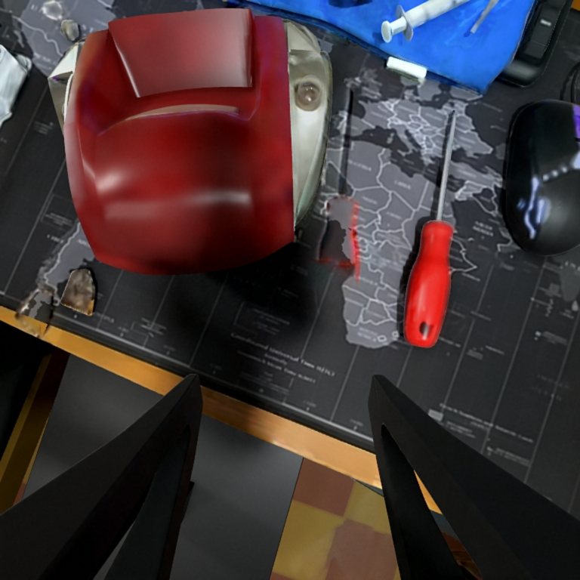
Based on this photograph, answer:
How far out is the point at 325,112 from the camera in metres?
0.241

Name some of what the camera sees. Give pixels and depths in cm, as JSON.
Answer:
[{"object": "red handled screwdriver", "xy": [421, 289], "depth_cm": 23.7}, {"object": "plastic syringe", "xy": [403, 18], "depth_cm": 23.5}]

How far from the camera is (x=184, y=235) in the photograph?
17.3cm

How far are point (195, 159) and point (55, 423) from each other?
2.905ft

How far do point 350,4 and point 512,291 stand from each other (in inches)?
10.06

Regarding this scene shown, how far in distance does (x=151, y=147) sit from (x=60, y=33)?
211 millimetres

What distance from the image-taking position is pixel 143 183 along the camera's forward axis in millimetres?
162

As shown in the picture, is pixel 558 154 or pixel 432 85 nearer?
pixel 558 154

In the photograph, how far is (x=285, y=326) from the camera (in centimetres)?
25.9

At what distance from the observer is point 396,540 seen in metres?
0.086

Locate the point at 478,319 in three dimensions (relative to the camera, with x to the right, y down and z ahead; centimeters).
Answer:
(14.8, 2.3, 26.2)

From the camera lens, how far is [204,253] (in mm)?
181

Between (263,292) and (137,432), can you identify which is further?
(263,292)

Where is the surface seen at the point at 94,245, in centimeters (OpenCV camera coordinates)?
(-10.9, -2.5, 18.5)

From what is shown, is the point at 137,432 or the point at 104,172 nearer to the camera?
the point at 137,432

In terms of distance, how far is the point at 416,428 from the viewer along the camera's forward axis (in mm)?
74

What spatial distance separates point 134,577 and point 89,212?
15.8 cm

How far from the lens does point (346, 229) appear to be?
264mm
